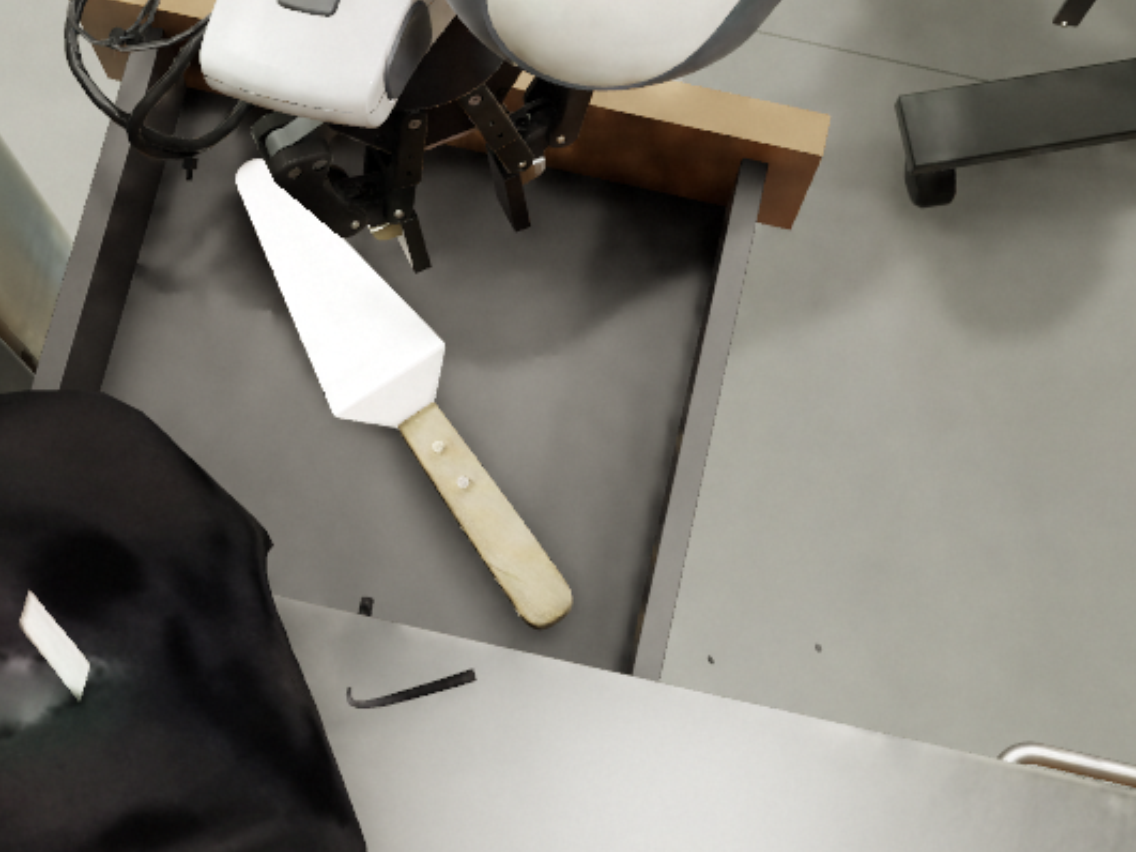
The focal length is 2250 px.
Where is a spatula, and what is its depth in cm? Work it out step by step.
Position in the image: (339, 332)
Edges: (368, 423), (444, 353)
Size in pixels = √((444 − 368)² + (423 − 353)²) = 103 px
Real size ≈ 4.8 cm
Depth = focal length × real size / size in pixels = 2250 × 4.8 / 103 = 104.9 cm
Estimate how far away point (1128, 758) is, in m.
1.715
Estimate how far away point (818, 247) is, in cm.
181.6
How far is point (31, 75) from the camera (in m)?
1.838
